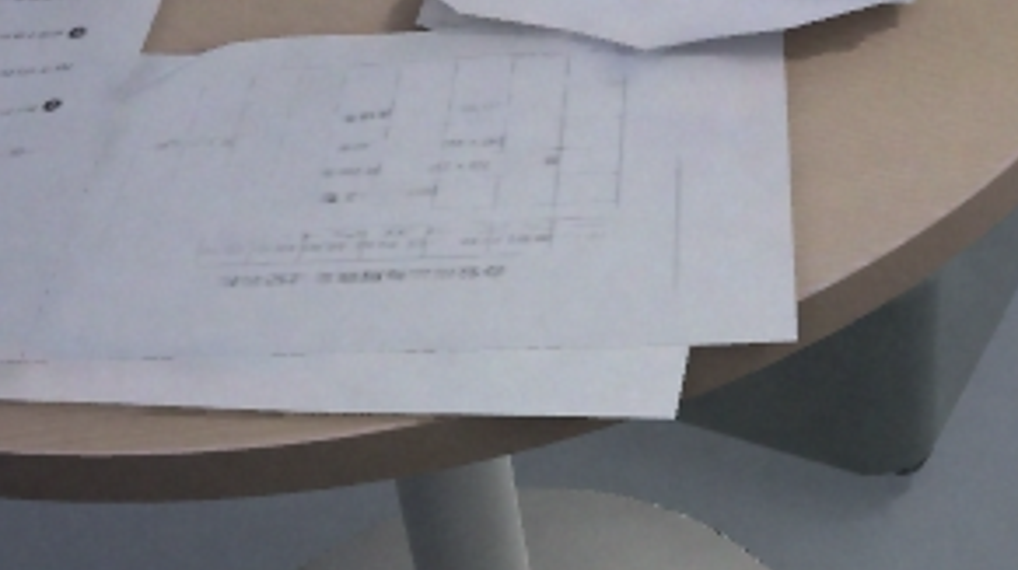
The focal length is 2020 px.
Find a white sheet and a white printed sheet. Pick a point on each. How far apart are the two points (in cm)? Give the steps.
White sheet: pixel (351, 375), depth ≈ 73.5 cm
White printed sheet: pixel (323, 239), depth ≈ 79.7 cm
Difference across the image ≈ 5.3 cm
Depth difference = 79.7 − 73.5 = 6.2 cm
Straight-line distance = √(difference across the image² + depth difference²) = √(5.3² + 6.2²) = 8.2 cm
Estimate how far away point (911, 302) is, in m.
1.503
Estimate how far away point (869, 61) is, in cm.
86.8
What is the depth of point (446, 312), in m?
0.757
